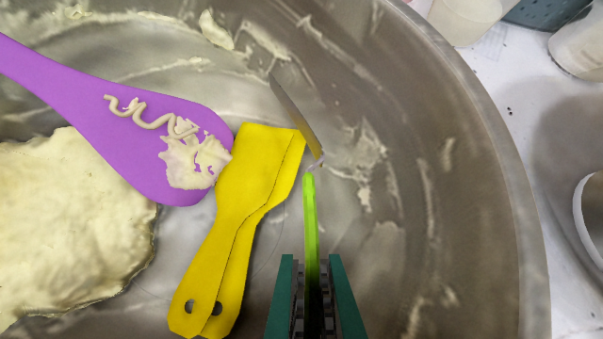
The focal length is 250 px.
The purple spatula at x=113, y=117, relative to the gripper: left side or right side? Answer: That's left.
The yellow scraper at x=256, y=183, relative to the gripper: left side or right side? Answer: That's left.
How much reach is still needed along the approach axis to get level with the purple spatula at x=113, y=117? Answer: About 10.0 centimeters, forward only.
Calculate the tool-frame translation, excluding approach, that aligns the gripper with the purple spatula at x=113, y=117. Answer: Move the gripper 13.6 centimeters left and 5.5 centimeters up.
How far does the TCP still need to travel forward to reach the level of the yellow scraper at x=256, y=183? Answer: Roughly 12.3 centimeters ahead of the tips.
